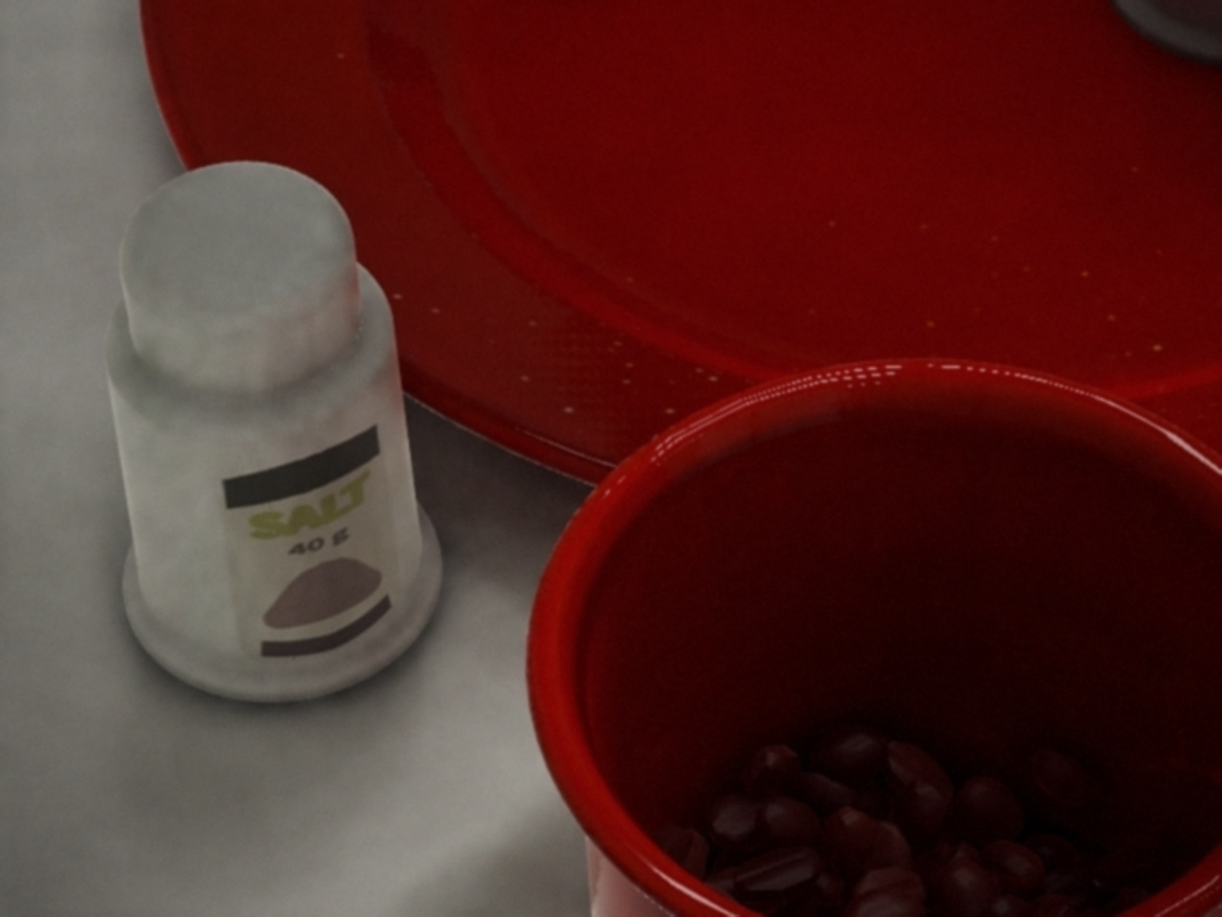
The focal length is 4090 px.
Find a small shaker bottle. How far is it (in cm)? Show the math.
Pixel: (285, 495)
Edge pixels: (129, 508), (411, 470)
Size in the image = √((411 − 129)² + (508 − 470)²) = 285 px
Actual size ≈ 3.8 cm
Depth = focal length × actual size ÷ size in the image = 4090 × 3.8 ÷ 285 = 54.5 cm
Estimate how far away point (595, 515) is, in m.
0.476
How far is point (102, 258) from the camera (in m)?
0.623
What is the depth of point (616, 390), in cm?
57.5
